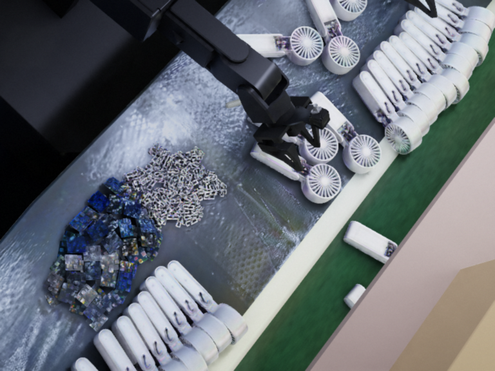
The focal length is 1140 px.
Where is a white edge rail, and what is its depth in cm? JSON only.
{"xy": [339, 212], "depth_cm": 209.6}
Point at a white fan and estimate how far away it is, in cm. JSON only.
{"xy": [312, 47], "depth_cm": 211.3}
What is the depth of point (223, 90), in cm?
205.8
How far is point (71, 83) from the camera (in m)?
2.486
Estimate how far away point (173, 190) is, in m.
1.961
